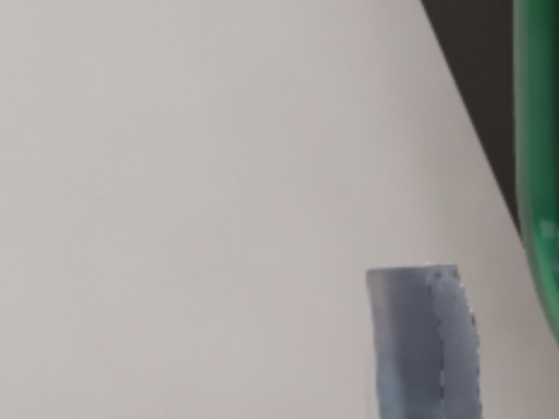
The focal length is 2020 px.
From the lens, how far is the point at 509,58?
1.098ft

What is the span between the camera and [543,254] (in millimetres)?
260

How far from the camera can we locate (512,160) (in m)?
0.34

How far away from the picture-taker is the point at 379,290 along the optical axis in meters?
0.16

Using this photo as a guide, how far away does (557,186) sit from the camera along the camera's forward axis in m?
0.26
